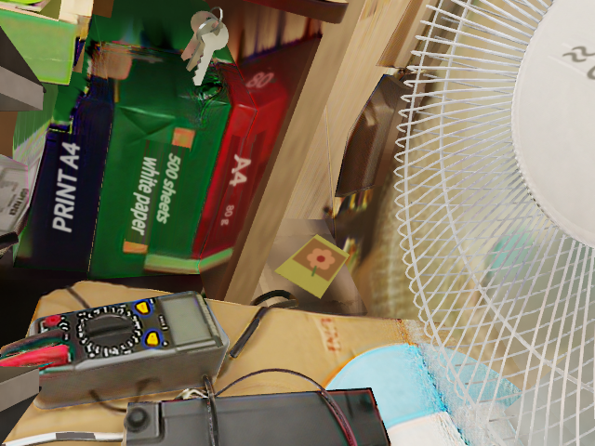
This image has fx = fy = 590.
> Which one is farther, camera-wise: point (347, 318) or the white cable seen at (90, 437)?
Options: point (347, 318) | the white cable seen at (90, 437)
point (347, 318)
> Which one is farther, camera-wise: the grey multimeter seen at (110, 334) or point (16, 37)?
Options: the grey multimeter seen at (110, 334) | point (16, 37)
the grey multimeter seen at (110, 334)
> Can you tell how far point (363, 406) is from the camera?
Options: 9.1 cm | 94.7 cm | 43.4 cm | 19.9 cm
43.4 cm
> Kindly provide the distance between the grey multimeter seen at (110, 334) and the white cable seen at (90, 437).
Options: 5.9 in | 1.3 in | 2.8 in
2.8 in
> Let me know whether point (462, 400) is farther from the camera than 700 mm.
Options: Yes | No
No
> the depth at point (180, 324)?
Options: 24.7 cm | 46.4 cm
46.4 cm
